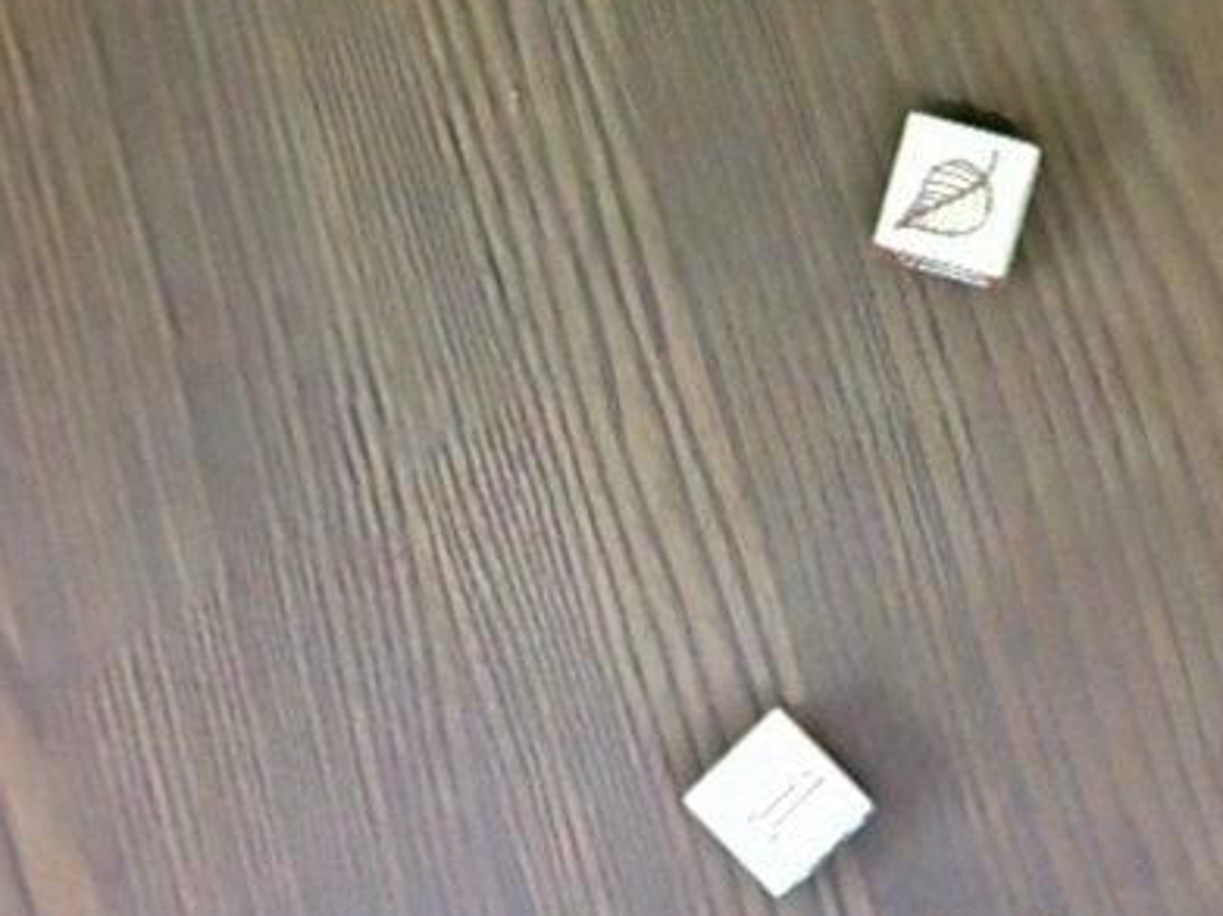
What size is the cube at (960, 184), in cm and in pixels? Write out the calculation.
Real span ≈ 3.4 cm
Edge pixels: (935, 274), (976, 131)
Apparent span = √((976 − 935)² + (274 − 131)²) = 149 px
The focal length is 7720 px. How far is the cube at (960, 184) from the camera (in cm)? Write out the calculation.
Distance = focal length × real span / apparent span = 7720 × 3.4 / 149 = 176.2 cm
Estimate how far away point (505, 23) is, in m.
1.713
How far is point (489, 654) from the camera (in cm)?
169.6
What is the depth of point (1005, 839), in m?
1.689
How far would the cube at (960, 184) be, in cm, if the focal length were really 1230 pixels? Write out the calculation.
Distance = focal length × real span / apparent span = 1230 × 3.4 / 149 = 28.1 cm
